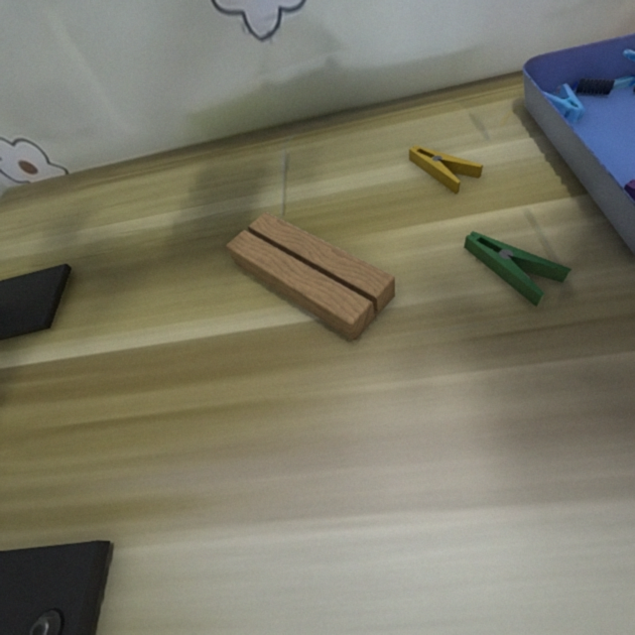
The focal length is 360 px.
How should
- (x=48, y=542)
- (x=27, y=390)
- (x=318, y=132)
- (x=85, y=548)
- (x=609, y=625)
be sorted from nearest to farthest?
(x=609, y=625) < (x=85, y=548) < (x=48, y=542) < (x=27, y=390) < (x=318, y=132)

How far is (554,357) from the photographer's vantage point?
22.1 cm

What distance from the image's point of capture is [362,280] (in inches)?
9.94

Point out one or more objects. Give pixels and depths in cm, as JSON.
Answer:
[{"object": "yellow peg", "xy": [422, 156], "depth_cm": 33.7}, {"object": "black ribbed cylinder", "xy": [597, 84], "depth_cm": 34.4}, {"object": "card holder", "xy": [268, 258], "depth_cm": 28.3}, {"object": "green peg", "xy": [512, 263], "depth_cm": 25.0}]

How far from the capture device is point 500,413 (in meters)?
0.209

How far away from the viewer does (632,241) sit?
0.244 meters

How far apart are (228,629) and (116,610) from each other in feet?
0.214

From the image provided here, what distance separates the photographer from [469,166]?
318 millimetres

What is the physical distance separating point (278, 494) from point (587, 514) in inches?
6.29

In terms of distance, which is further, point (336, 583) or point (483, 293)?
point (483, 293)

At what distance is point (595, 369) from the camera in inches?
8.35

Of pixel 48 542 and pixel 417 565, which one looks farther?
pixel 48 542

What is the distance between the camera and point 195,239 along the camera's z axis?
0.353 m

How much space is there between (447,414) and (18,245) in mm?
487

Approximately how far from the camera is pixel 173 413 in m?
0.251

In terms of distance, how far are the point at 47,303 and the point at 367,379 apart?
30.3 cm

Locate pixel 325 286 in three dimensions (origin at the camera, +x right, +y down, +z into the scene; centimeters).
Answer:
(0.6, -2.2, 25.6)

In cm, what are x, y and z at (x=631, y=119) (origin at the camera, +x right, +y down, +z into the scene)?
(28.5, -17.9, 32.2)
